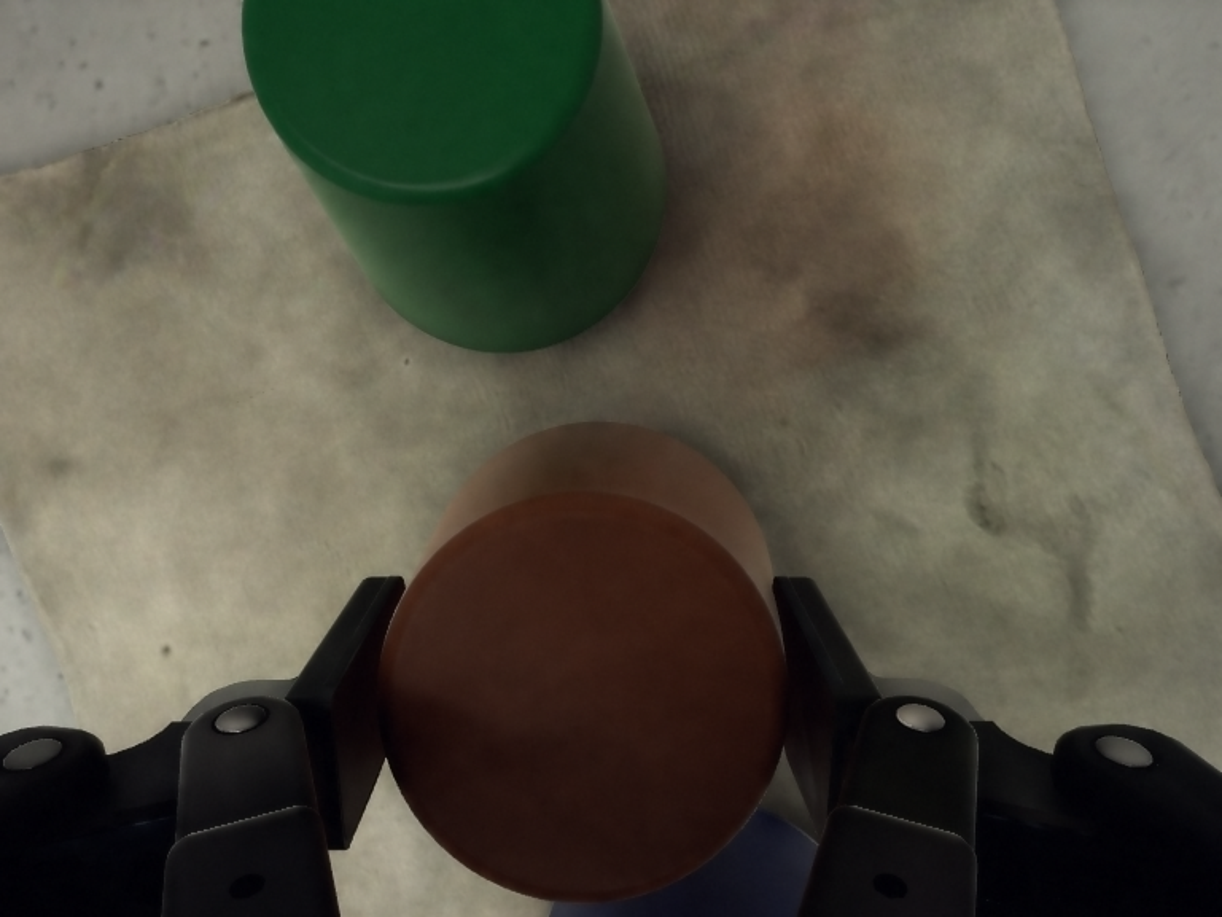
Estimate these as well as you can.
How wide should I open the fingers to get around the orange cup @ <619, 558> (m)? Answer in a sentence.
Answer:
To grasp the orange cup @ <619, 558>, the gripper must open about 0.052 m.
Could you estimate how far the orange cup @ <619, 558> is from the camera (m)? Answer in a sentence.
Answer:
The distance between the camera and the orange cup @ <619, 558> comes out to 0.106 m.
